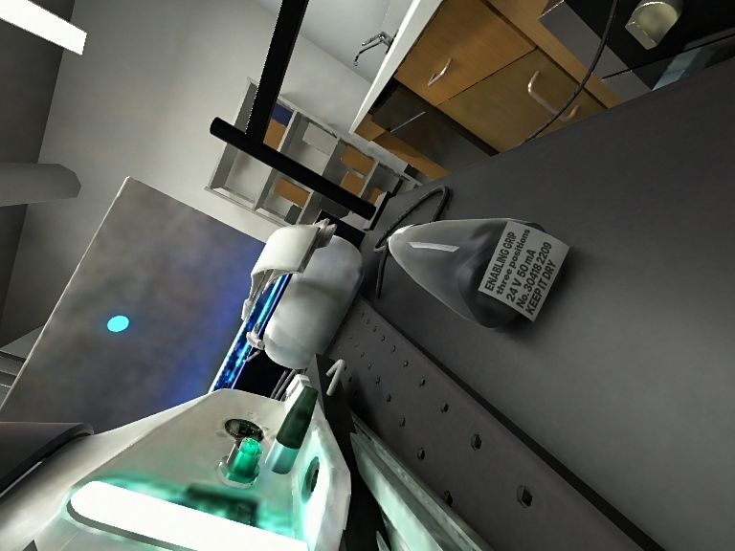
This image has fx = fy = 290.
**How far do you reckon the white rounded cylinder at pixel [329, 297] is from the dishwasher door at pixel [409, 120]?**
Looks like 39.5 in.

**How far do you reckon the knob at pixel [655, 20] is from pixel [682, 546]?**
Looks like 16.7 in.

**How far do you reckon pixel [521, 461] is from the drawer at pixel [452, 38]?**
Looks like 26.7 in.

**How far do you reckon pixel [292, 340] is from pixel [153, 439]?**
Looks like 8.4 in.

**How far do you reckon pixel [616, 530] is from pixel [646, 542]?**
Looks like 0.3 in.

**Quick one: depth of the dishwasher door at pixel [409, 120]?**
That's 43.5 in.

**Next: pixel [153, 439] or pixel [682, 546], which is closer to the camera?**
Pixel [682, 546] is nearer the lens.

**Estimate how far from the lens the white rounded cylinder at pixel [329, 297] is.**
It's about 13.2 in away.

